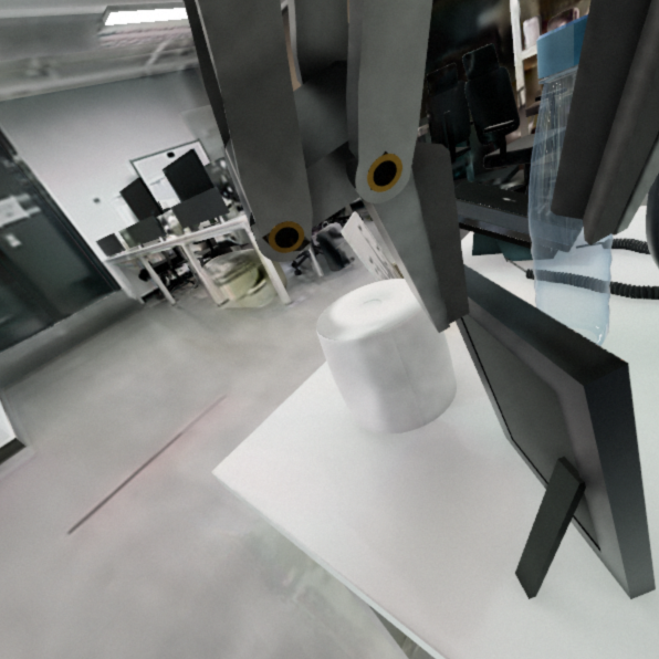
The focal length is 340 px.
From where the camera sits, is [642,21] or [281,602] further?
[281,602]

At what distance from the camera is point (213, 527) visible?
4.123ft

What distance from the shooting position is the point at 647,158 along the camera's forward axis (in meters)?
0.082

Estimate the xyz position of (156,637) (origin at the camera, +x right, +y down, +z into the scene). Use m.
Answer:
(-0.509, 0.943, 0.986)

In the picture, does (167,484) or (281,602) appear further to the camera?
(167,484)

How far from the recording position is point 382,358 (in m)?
0.255

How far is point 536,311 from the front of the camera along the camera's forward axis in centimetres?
11.7

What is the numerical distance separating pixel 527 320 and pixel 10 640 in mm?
1944

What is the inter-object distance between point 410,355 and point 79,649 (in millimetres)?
1540

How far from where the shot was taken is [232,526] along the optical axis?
1226mm

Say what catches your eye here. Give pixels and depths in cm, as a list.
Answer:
- white paper roll (384, 387): 26.5 cm

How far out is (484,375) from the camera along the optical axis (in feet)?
0.658

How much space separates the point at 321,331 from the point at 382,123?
23.9 centimetres

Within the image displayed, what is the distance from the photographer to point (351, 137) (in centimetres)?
5.2

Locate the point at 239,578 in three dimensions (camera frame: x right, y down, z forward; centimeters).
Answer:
(-27.5, 81.0, 104.0)

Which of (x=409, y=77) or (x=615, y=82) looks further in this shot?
(x=615, y=82)

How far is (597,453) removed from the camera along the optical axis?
98 millimetres

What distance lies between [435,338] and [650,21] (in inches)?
8.50
